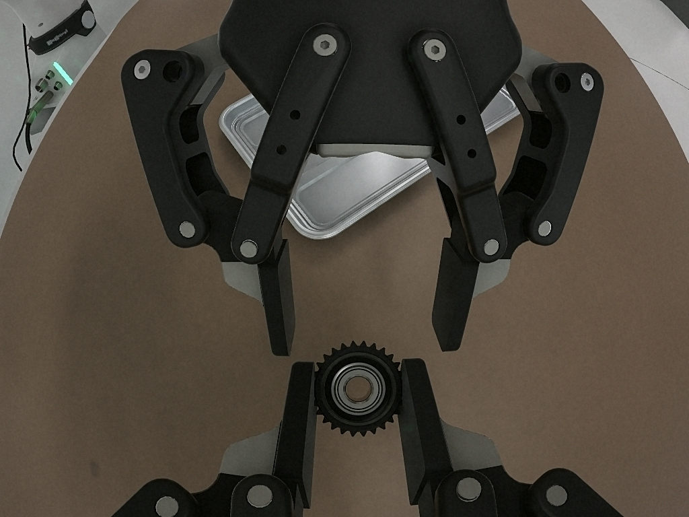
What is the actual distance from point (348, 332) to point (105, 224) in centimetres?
20.7

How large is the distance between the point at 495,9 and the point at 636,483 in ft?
1.017

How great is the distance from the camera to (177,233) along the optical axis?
0.087 metres

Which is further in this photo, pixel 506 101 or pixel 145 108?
pixel 506 101

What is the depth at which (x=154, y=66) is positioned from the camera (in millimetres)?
66

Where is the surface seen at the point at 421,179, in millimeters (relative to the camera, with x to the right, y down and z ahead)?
(54, -55, 222)

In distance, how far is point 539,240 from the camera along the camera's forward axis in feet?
0.295

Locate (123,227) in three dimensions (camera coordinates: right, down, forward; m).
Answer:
(-0.169, -0.024, 0.213)

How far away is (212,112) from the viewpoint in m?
0.249

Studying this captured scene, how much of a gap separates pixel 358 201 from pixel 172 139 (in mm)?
150

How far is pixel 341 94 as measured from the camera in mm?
75

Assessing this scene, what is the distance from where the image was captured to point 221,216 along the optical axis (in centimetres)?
9.1

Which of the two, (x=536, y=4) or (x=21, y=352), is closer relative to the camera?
(x=21, y=352)

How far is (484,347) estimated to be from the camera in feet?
0.598

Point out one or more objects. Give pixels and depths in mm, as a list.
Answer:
- black bearing gear (376,375): 90 mm

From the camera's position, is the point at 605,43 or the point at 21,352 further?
the point at 605,43

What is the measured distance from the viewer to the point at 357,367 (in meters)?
0.091

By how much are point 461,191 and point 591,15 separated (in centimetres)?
64.6
